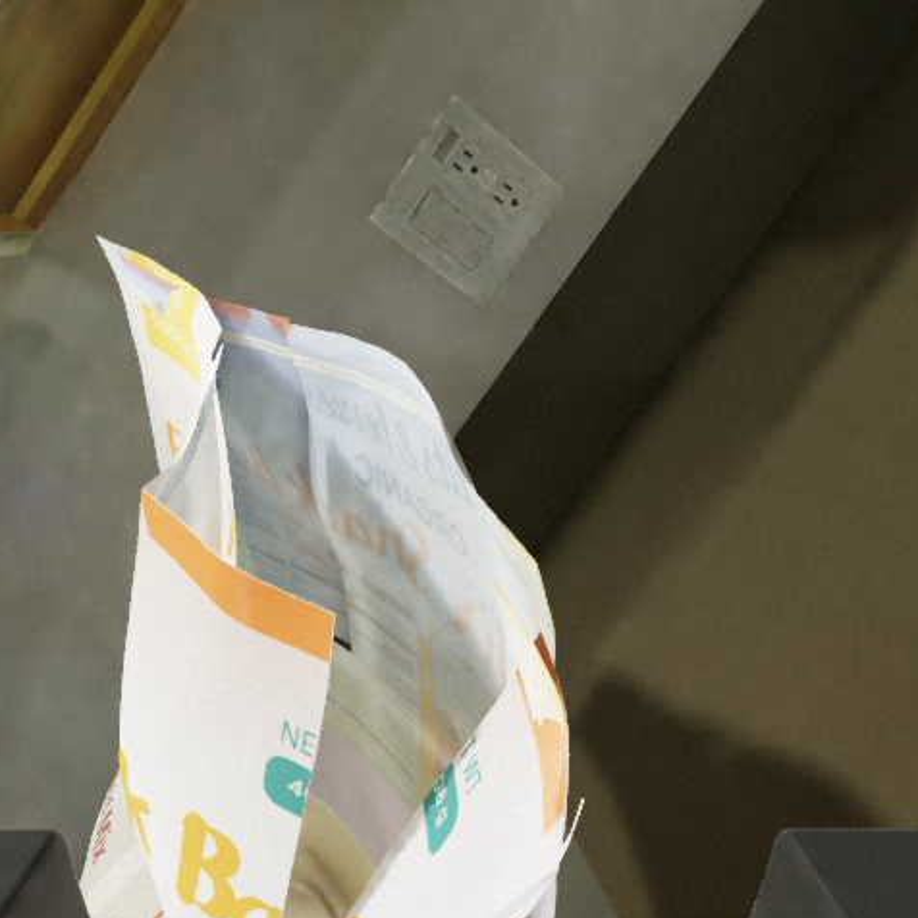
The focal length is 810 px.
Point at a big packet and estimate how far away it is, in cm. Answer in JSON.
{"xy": [421, 760], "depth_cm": 28.0}
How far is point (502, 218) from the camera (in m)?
0.62
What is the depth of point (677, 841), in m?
0.40
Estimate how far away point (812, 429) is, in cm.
48.0
